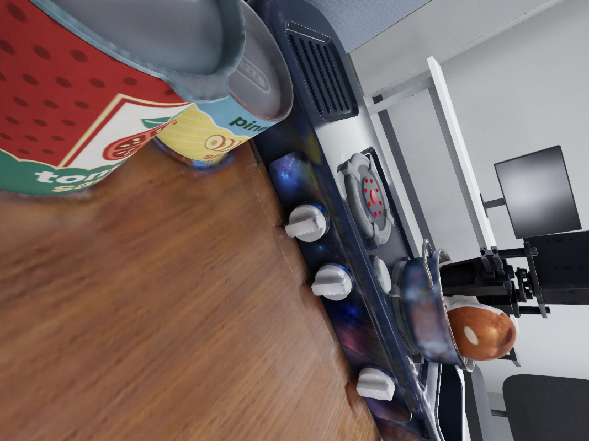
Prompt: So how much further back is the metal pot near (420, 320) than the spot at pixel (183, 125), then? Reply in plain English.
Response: In this image, the metal pot near (420, 320) is behind the spot at pixel (183, 125) by roughly 3.5 inches.

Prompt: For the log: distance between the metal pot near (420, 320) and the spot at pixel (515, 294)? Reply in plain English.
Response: The distance separating the metal pot near (420, 320) and the spot at pixel (515, 294) is roughly 3.4 inches.

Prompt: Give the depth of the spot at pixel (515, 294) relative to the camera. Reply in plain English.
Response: The z-distance from the camera to the spot at pixel (515, 294) is 9.4 inches.

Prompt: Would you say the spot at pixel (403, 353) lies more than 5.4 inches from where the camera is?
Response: yep

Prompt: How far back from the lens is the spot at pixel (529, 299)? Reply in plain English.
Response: In this image, the depth of the spot at pixel (529, 299) is roughly 8.8 inches.

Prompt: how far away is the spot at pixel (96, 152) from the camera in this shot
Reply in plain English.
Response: The spot at pixel (96, 152) sits 3.0 inches from the camera.

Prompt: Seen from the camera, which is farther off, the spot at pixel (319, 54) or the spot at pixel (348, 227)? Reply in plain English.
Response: Of the spot at pixel (319, 54) and the spot at pixel (348, 227), the more distant from the viewpoint is the spot at pixel (319, 54).

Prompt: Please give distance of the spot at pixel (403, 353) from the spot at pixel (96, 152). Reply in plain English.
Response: The actual distance between the spot at pixel (403, 353) and the spot at pixel (96, 152) is close to 9.3 inches.

